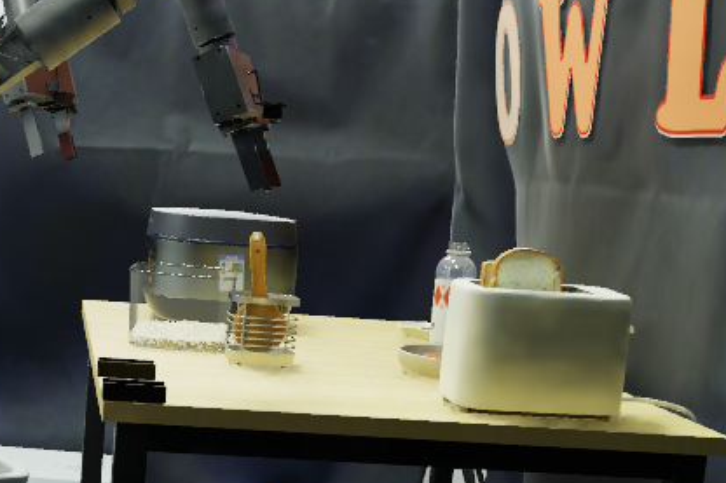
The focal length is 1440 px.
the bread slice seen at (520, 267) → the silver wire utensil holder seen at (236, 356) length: 0.5 meters
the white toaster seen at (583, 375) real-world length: 0.2 meters
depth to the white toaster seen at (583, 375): 1.8 meters
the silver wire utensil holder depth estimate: 2.1 meters
